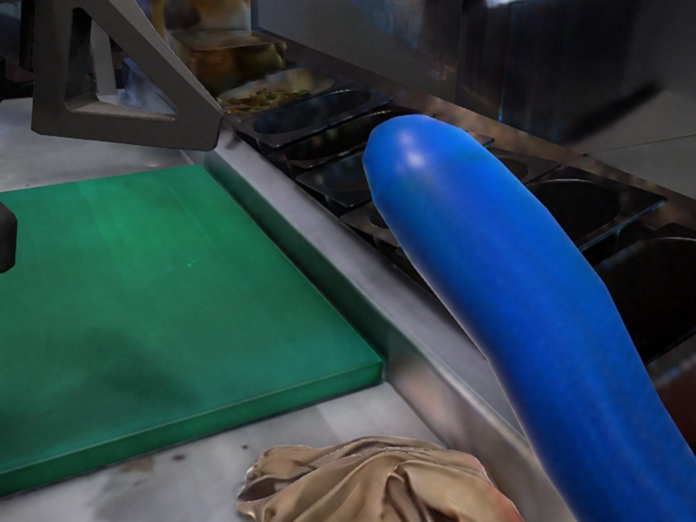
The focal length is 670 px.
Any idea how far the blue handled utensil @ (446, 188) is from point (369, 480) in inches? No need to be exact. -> Estimated: 9 inches.
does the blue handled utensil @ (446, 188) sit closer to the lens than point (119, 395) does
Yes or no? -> Yes.
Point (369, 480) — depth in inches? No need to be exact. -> About 13 inches.
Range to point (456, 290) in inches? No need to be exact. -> Estimated at 5 inches.
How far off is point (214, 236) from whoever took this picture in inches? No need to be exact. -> Around 25 inches.
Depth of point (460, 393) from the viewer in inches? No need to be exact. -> It's roughly 15 inches from the lens.
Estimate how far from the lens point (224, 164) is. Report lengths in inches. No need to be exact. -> Roughly 29 inches from the viewpoint.
